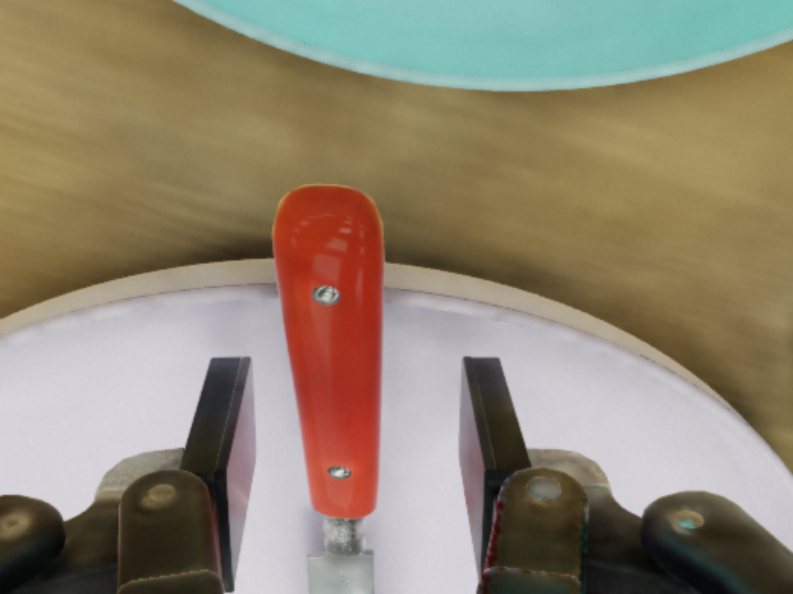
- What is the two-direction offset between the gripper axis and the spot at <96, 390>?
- left 56 mm / down 13 mm
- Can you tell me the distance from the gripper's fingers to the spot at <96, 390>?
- 63 mm
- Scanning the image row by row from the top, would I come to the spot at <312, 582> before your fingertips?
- no
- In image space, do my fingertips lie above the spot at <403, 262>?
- no
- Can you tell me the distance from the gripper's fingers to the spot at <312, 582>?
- 73 mm
